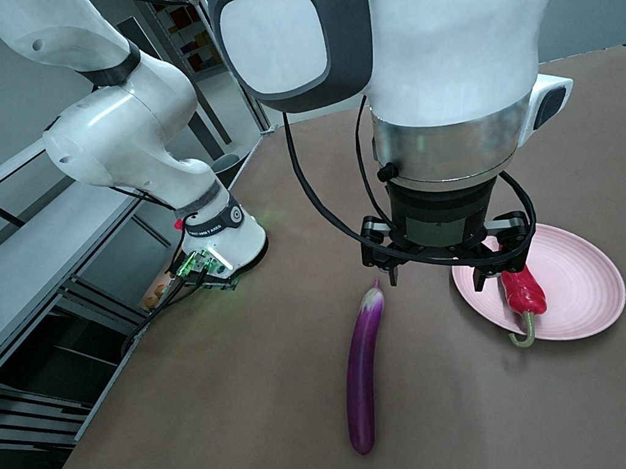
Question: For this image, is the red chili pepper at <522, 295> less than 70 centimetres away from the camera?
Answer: yes

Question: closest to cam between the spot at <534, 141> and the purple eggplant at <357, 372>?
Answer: the purple eggplant at <357, 372>

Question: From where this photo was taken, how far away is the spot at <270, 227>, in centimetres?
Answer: 70.4 centimetres

